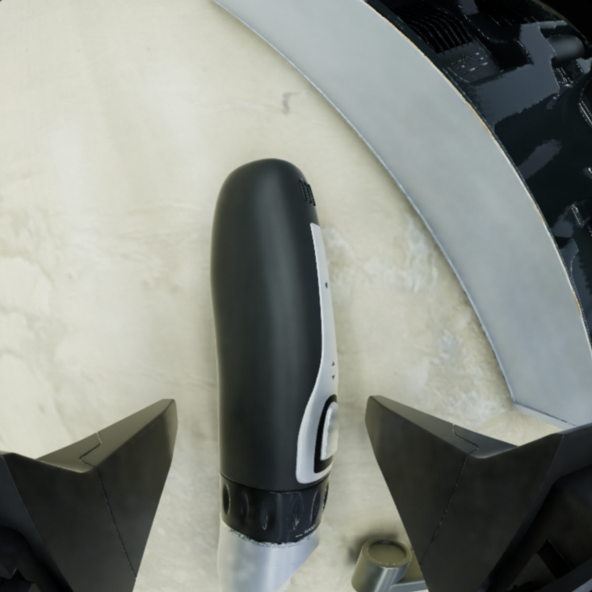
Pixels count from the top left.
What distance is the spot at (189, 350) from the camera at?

roughly 4.8in

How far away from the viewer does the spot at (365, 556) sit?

roughly 4.4in

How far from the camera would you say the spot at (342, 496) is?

roughly 5.1in

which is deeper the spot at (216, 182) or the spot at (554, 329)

the spot at (216, 182)

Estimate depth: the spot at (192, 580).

roughly 4.5in

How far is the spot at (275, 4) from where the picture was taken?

roughly 4.1in

